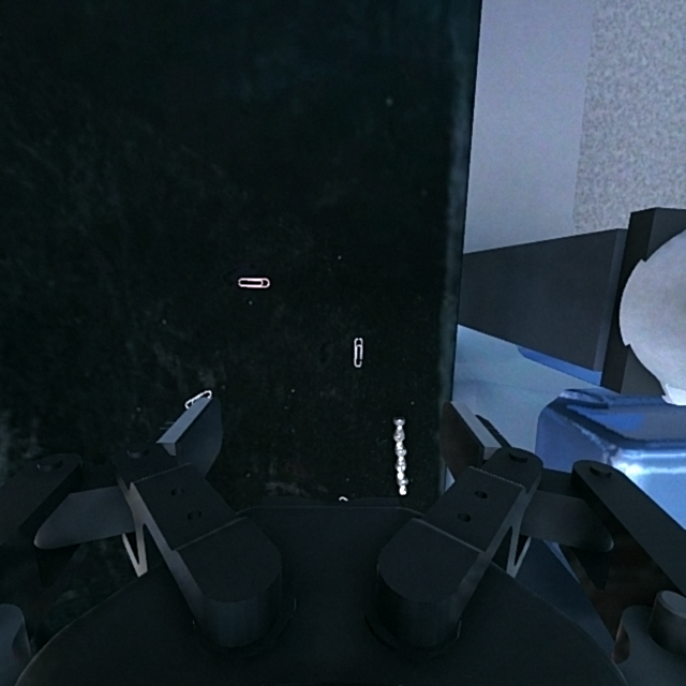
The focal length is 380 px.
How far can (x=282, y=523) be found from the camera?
76 mm

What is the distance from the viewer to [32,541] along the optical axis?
0.075m

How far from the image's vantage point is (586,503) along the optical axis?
0.295ft

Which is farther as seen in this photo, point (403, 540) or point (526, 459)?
point (526, 459)

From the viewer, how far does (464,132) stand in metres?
0.332

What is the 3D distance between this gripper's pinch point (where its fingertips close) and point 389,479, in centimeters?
26.4

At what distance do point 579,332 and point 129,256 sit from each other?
453 mm

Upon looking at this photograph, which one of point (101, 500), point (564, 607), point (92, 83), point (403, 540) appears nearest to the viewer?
point (403, 540)

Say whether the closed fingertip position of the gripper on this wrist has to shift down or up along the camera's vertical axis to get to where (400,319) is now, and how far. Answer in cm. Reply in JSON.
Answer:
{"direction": "up", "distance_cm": 5.1}

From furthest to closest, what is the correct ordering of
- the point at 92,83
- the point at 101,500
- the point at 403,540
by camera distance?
the point at 92,83 > the point at 101,500 > the point at 403,540

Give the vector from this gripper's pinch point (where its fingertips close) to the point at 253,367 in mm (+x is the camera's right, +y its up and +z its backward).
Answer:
(-81, 7, -205)

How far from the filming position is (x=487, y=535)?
66mm

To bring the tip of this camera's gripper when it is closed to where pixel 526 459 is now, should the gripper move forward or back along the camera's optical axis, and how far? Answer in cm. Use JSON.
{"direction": "back", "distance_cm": 5.3}

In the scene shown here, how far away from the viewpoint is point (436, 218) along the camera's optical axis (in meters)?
0.343

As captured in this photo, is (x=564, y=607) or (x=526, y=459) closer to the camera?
(x=526, y=459)

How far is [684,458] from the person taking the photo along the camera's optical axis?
1.295 ft

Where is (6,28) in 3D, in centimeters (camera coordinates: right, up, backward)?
(-26.7, 25.0, -29.8)

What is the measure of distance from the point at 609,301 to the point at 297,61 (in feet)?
1.187

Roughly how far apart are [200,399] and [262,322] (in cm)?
21.8

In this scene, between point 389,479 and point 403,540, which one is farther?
point 389,479

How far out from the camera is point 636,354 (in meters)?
0.350

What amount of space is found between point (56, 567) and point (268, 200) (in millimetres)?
303

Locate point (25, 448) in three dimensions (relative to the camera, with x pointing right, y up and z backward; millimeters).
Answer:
(-303, -101, -357)

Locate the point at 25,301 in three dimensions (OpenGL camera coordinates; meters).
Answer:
(-0.283, 0.037, -0.334)

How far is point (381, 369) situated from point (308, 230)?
5.75 inches

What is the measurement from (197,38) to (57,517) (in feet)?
1.203

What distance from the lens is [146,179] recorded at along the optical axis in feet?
1.059
